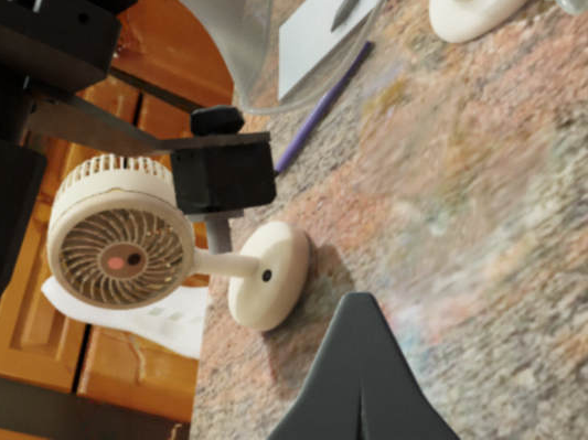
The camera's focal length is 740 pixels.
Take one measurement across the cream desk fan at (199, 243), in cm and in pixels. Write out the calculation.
Physical size ≈ 16.6 cm
Edges: (49, 222), (309, 259)
Size in the image = √((309 - 49)² + (259 - 222)²) = 263 px
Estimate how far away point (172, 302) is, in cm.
164.4
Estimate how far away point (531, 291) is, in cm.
34.0
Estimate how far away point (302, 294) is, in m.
0.497
